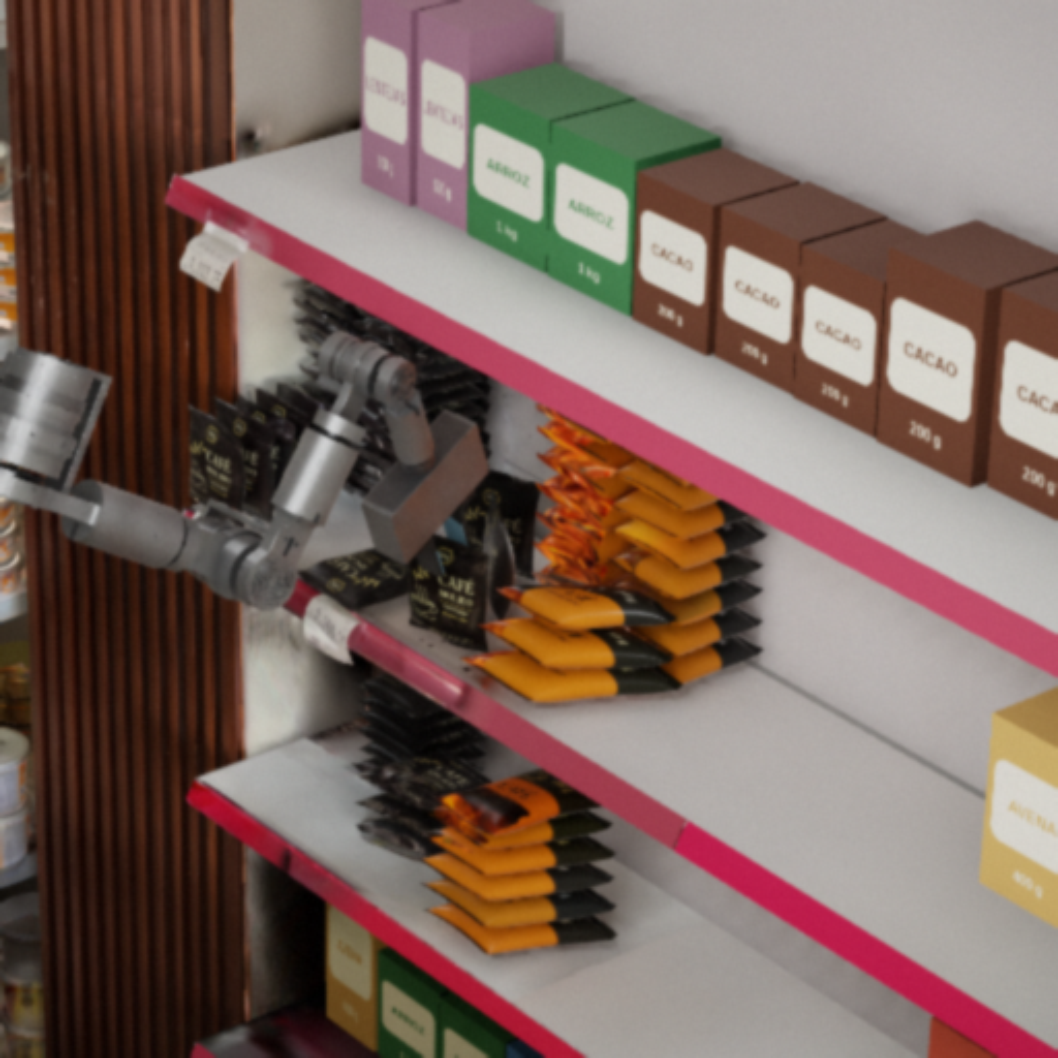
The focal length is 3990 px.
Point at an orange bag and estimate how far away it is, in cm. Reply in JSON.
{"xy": [470, 852], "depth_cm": 454.1}
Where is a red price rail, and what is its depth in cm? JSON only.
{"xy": [558, 761], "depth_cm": 426.8}
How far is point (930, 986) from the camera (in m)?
3.87
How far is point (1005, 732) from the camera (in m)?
3.95
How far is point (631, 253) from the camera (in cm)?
421.0
